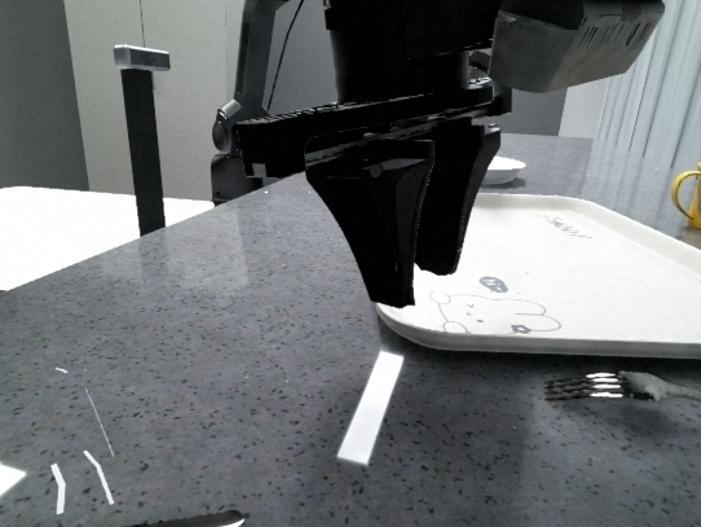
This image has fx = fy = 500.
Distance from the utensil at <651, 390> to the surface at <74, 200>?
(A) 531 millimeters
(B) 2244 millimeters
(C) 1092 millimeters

(C) 1092 millimeters

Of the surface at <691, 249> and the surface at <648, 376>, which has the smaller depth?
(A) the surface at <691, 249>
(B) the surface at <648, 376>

(B) the surface at <648, 376>

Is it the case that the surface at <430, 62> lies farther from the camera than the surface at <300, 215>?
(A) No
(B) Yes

(A) No

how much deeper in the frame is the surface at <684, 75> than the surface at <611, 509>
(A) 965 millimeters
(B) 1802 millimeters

(A) 965 millimeters

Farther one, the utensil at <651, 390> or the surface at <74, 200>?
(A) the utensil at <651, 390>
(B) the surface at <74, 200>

(B) the surface at <74, 200>

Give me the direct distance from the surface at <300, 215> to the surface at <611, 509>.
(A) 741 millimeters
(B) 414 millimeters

(B) 414 millimeters

